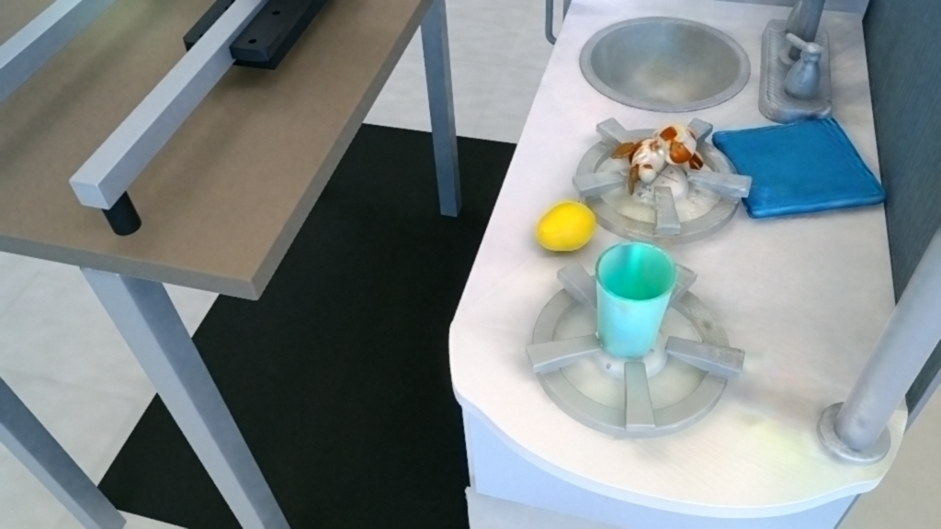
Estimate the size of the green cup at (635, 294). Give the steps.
Real size ≈ 7.5 cm
Opposite edges: (635, 242), (635, 357)
Size in the image = 357 − 242 = 115 px
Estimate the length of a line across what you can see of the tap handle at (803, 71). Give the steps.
Real size ≈ 5.1 cm
Opposite edges: (803, 40), (803, 100)
Size in the image = 100 − 40 = 60 px
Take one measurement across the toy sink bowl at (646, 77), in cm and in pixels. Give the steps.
Real size ≈ 16.3 cm
Opposite edges: (578, 64), (750, 64)
Size in the image = 750 − 578 = 172 px
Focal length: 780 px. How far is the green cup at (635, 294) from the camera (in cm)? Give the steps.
Distance from the camera = focal length × real size ÷ size in the image = 780 × 7.5 ÷ 115 = 50.9 cm
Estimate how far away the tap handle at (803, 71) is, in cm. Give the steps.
Distance from the camera = focal length × real size ÷ size in the image = 780 × 5.1 ÷ 60 = 66.3 cm
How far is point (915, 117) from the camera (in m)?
0.58
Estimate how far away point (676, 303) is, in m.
0.55
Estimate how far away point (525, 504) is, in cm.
70.4
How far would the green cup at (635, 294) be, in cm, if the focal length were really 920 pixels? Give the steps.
Distance from the camera = focal length × real size ÷ size in the image = 920 × 7.5 ÷ 115 = 60.0 cm
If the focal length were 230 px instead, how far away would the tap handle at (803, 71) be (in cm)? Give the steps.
Distance from the camera = focal length × real size ÷ size in the image = 230 × 5.1 ÷ 60 = 19.6 cm
